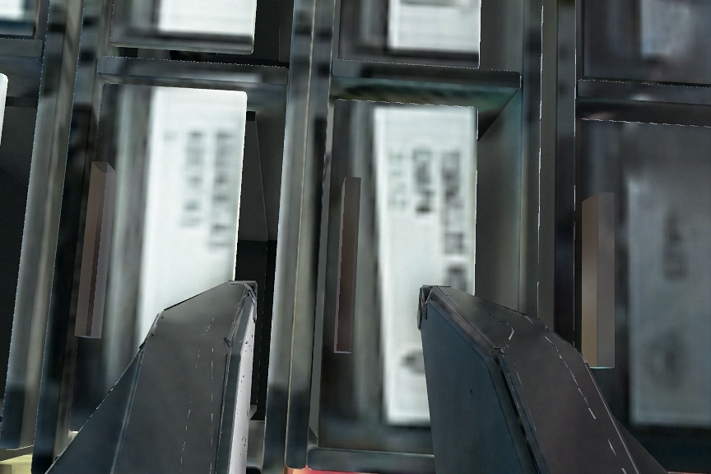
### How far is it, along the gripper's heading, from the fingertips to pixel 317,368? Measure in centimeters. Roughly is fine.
About 3 centimeters, forward only.

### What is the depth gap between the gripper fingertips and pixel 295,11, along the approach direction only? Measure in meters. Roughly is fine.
Pixel 295,11: 0.03 meters.

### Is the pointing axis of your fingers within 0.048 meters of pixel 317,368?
yes

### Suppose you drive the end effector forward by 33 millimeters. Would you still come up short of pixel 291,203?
no

